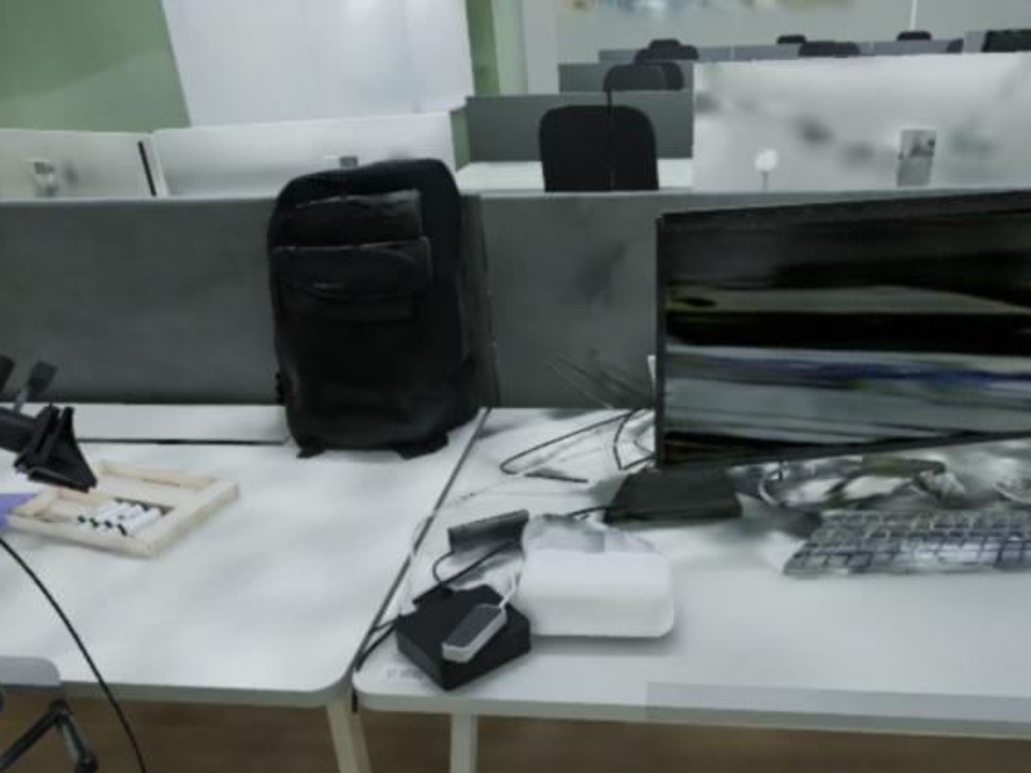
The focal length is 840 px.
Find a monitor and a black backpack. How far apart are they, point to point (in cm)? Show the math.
Monitor: at (917, 305), depth ≈ 111.3 cm
Black backpack: at (409, 314), depth ≈ 139.4 cm
Offset in the image plane ≈ 74.4 cm
Depth offset = 139.4 - 111.3 = 28.1 cm
Distance = √(offset in the image plane² + depth offset²) = √(74.4² + 28.1²) = 79.5 cm
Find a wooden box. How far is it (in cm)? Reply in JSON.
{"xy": [186, 498], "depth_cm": 133.8}
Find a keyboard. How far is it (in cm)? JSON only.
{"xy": [903, 538], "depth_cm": 114.5}
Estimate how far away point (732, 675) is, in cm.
94.4
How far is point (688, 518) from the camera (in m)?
1.232
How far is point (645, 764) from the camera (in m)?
1.731
